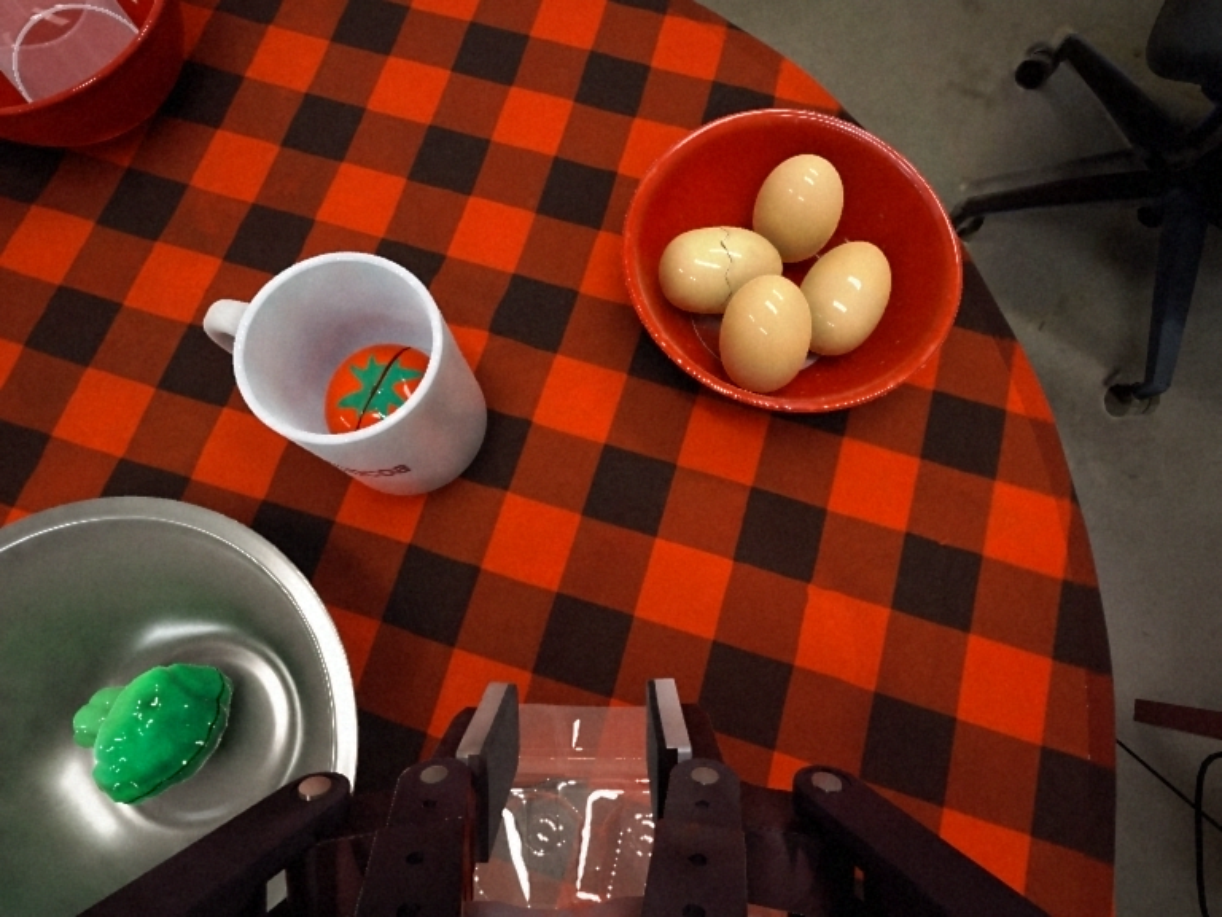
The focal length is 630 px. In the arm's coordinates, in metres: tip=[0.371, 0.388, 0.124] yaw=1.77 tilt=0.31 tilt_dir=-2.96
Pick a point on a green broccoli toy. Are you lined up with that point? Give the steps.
Green broccoli toy: at (147, 745)
Going straight down, the gripper lands at: (595, 663)
Offset right in the picture ≈ -0.181 m
Offset up in the picture ≈ -0.028 m
Picture right, in the arm's axes = (cos(yaw), sin(yaw)) = (cos(1.77), sin(1.77)) = (-0.198, 0.980)
Picture up, in the arm's axes = (-sin(yaw), cos(yaw)) = (-0.980, -0.198)
Move = offset right × picture right + offset up × picture up = -0.181 × (-0.198, 0.980) + (-0.028) × (-0.980, -0.198) = (0.063, -0.172) m
Goal = tip + move = (0.371, 0.388) + (0.063, -0.172) = (0.434, 0.216) m
Distance to move = √(0.063² + (-0.172)²) = 0.183 m
Lined up (within 0.02 m)? 0.183 ≥ 0.02, so no
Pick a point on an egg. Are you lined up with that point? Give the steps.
Egg: at (767, 352)
Going straight down, the gripper lands at: (595, 663)
Offset right in the picture ≈ 0.082 m
Offset up in the picture ≈ 0.144 m
Picture right, in the arm's axes = (cos(yaw), sin(yaw)) = (cos(1.77), sin(1.77)) = (-0.198, 0.980)
Picture up, in the arm's axes = (-sin(yaw), cos(yaw)) = (-0.980, -0.198)
Move = offset right × picture right + offset up × picture up = 0.082 × (-0.198, 0.980) + 0.144 × (-0.980, -0.198) = (-0.157, 0.052) m
Goal = tip + move = (0.371, 0.388) + (-0.157, 0.052) = (0.214, 0.440) m
Distance to move = √((-0.157)² + 0.052²) = 0.165 m
Lined up (within 0.02 m)? 0.165 ≥ 0.02, so no
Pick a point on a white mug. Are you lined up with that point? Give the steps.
White mug: at (263, 339)
Going straight down, the gripper lands at: (595, 663)
Offset right in the picture ≈ -0.135 m
Offset up in the picture ≈ 0.133 m
Picture right, in the arm's axes = (cos(yaw), sin(yaw)) = (cos(1.77), sin(1.77)) = (-0.198, 0.980)
Picture up, in the arm's axes = (-sin(yaw), cos(yaw)) = (-0.980, -0.198)
Move = offset right × picture right + offset up × picture up = -0.135 × (-0.198, 0.980) + 0.133 × (-0.980, -0.198) = (-0.104, -0.159) m
Goal = tip + move = (0.371, 0.388) + (-0.104, -0.159) = (0.267, 0.229) m
Distance to move = √((-0.104)² + (-0.159)²) = 0.190 m
Lined up (within 0.02 m)? 0.190 ≥ 0.02, so no
